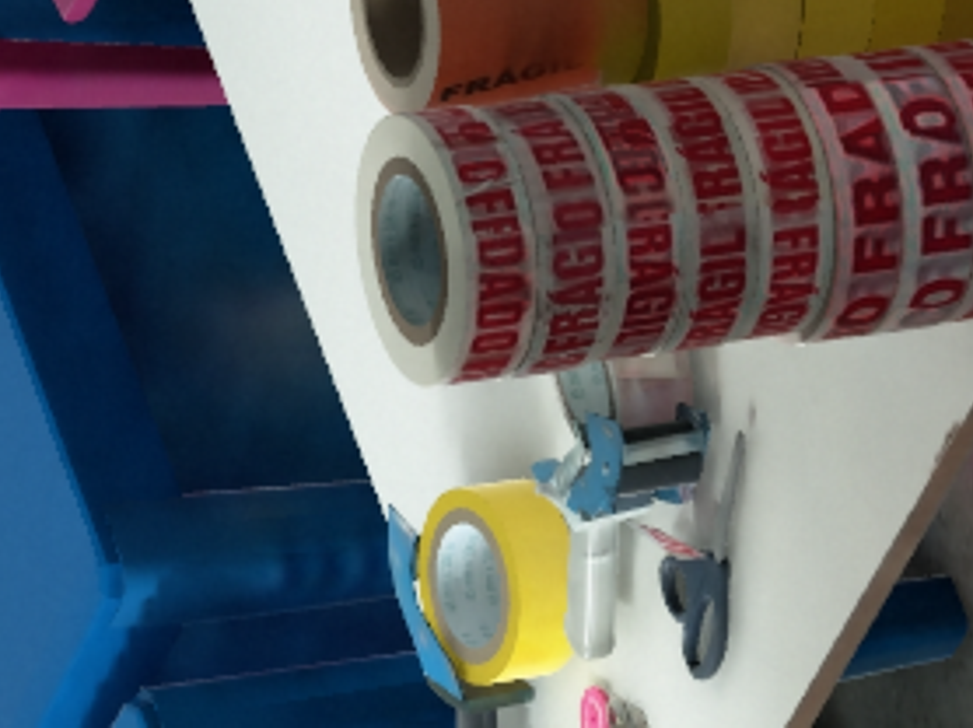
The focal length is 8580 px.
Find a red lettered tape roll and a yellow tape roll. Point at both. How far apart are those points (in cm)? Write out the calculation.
Red lettered tape roll: at (575, 190), depth ≈ 434.4 cm
Yellow tape roll: at (698, 33), depth ≈ 446.9 cm
Offset in the image plane ≈ 9.8 cm
Depth offset = 446.9 - 434.4 = 12.5 cm
Distance = √(offset in the image plane² + depth offset²) = √(9.8² + 12.5²) = 15.9 cm
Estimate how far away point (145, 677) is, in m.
6.153
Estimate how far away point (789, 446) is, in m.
4.862
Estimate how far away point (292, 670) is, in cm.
604.5
